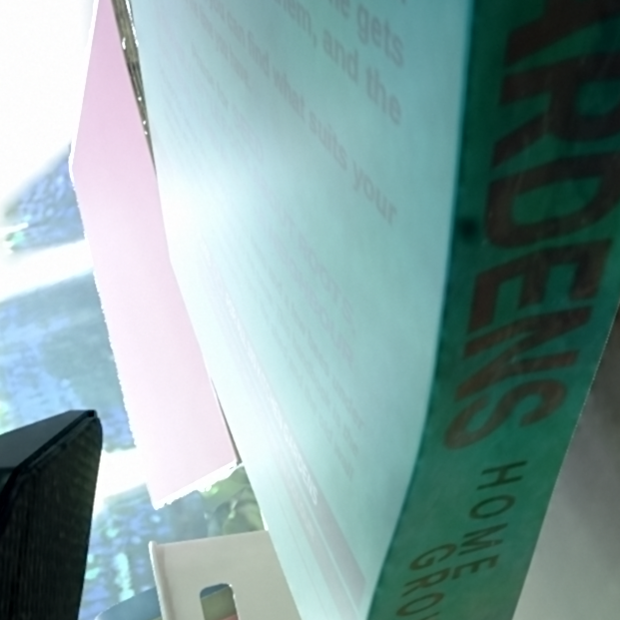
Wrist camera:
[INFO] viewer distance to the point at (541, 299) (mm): 100
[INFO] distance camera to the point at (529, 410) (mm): 115
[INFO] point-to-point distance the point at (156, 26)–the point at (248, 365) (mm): 83
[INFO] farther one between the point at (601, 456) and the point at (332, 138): point at (601, 456)
